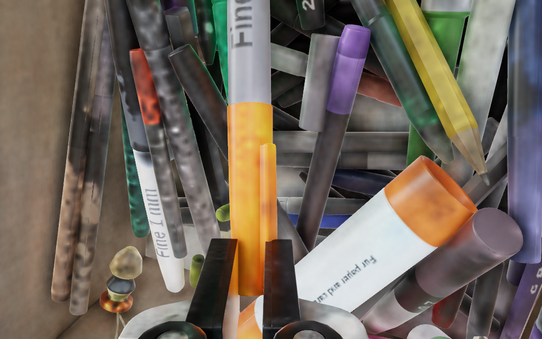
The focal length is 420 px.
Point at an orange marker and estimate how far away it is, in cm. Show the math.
Location: (249, 43)
Edge pixels: (228, 148), (275, 147)
Size in pixels = sqrt((275 - 228)^2 + (148 - 147)^2) = 47 px
Real size ≈ 1.3 cm
Depth = focal length * real size / size in pixels = 420 * 1.3 / 47 = 11.6 cm
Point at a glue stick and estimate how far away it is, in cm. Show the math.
Location: (350, 268)
Edge pixels: (354, 213), (404, 271)
Size in pixels = sqrt((404 - 354)^2 + (271 - 213)^2) = 77 px
Real size ≈ 2.3 cm
Depth = focal length * real size / size in pixels = 420 * 2.3 / 77 = 12.5 cm
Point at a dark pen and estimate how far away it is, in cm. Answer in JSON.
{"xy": [206, 101], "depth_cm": 12.3}
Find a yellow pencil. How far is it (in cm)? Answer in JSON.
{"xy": [429, 52], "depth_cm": 11.4}
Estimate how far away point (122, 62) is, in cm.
12.7
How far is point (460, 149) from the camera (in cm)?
11.0
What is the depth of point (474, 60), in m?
0.118
